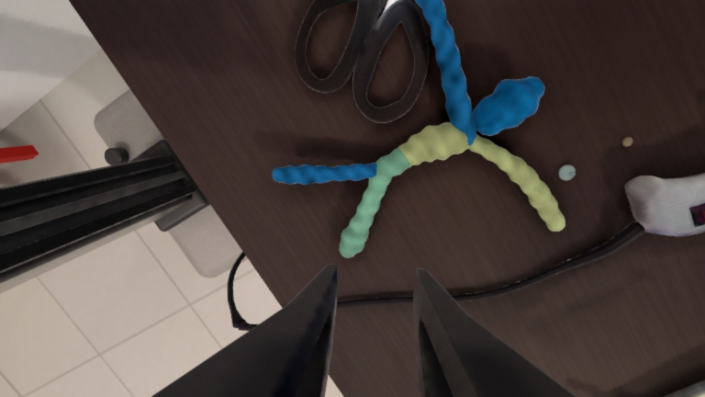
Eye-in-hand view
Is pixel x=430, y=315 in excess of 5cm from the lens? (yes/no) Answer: yes
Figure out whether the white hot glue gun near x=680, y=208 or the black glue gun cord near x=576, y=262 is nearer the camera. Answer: the white hot glue gun
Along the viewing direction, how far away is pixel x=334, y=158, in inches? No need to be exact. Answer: 8in
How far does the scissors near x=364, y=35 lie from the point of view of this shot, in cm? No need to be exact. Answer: 17cm
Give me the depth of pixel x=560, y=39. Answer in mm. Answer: 168mm
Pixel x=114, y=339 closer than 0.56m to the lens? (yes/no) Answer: no
